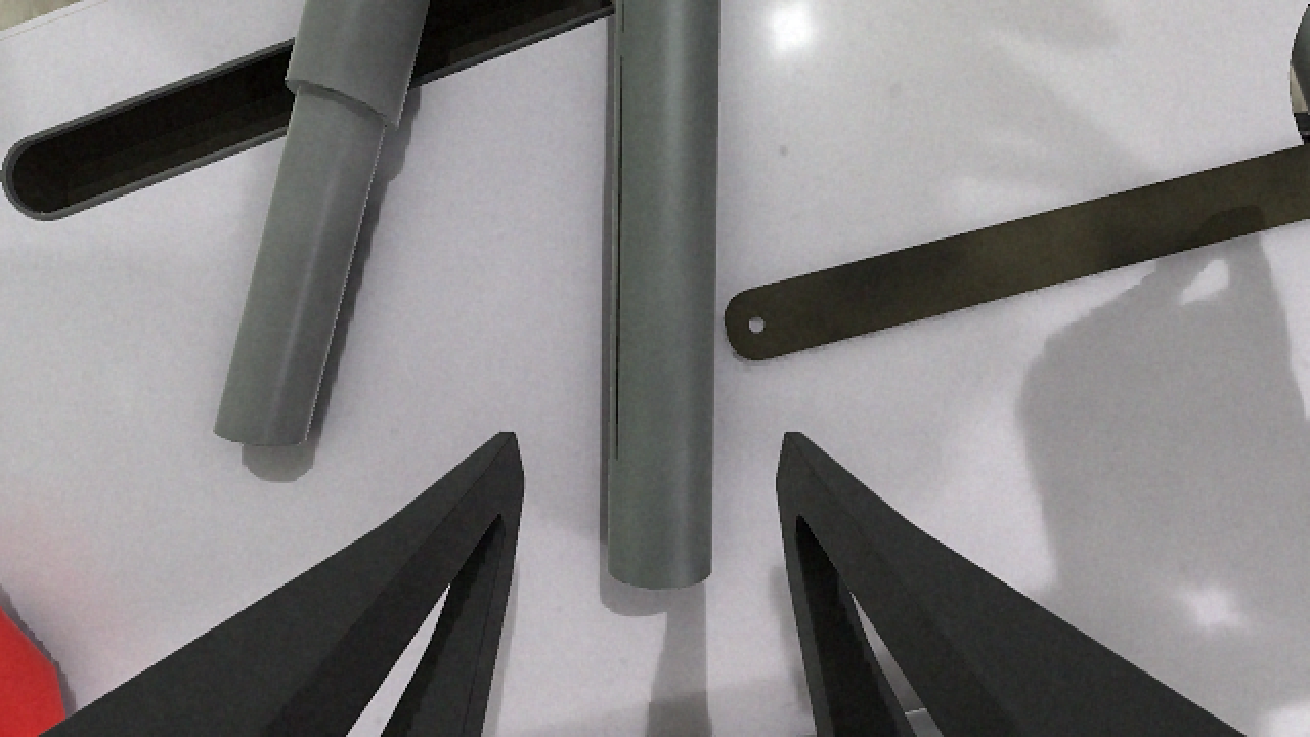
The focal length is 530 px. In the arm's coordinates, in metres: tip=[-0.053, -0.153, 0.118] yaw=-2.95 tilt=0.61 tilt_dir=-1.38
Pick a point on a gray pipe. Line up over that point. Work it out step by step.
Gray pipe: pixel (641, 443)
Where the gripper would land: (651, 437)
Error right in the image ~ -0.002 m
Error up in the image ~ -0.002 m
Image right, in the arm's axes = (cos(yaw), sin(yaw)) = (cos(-2.95), sin(-2.95)) = (-0.982, -0.190)
Image up, in the arm's axes = (-sin(yaw), cos(yaw)) = (0.190, -0.982)
Move = error right * image right + error up * image up = -0.002 * (-0.982, -0.190) + (-0.002) * (0.190, -0.982) = (0.002, 0.002) m
Target = tip + move = (-0.053, -0.153) + (0.002, 0.002) = (-0.051, -0.151) m
Length of the move = sqrt(0.002**2 + 0.002**2) = 0.003 m
Lined up to begin with (within 0.02 m)? 0.003 < 0.02, so yes
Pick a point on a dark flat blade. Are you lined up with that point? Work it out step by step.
Dark flat blade: pixel (901, 281)
Where the gripper would land: (651, 437)
Error right in the image ~ 0.072 m
Error up in the image ~ 0.041 m
Image right, in the arm's axes = (cos(yaw), sin(yaw)) = (cos(-2.95), sin(-2.95)) = (-0.982, -0.190)
Image up, in the arm's axes = (-sin(yaw), cos(yaw)) = (0.190, -0.982)
Move = error right * image right + error up * image up = 0.072 * (-0.982, -0.190) + 0.041 * (0.190, -0.982) = (-0.063, -0.054) m
Target = tip + move = (-0.053, -0.153) + (-0.063, -0.054) = (-0.116, -0.207) m
Length of the move = sqrt((-0.063)**2 + (-0.054)**2) = 0.083 m
Lined up (within 0.02 m)? 0.083 >= 0.02, so no
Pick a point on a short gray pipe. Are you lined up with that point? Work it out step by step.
Short gray pipe: pixel (277, 359)
Where the gripper would land: (651, 437)
Error right in the image ~ -0.095 m
Error up in the image ~ 0.019 m
Image right, in the arm's axes = (cos(yaw), sin(yaw)) = (cos(-2.95), sin(-2.95)) = (-0.982, -0.190)
Image up, in the arm's axes = (-sin(yaw), cos(yaw)) = (0.190, -0.982)
Move = error right * image right + error up * image up = -0.095 * (-0.982, -0.190) + 0.019 * (0.190, -0.982) = (0.097, -0.001) m
Target = tip + move = (-0.053, -0.153) + (0.097, -0.001) = (0.044, -0.154) m
Length of the move = sqrt(0.097**2 + (-0.001)**2) = 0.097 m
Lined up (within 0.02 m)? 0.097 >= 0.02, so no
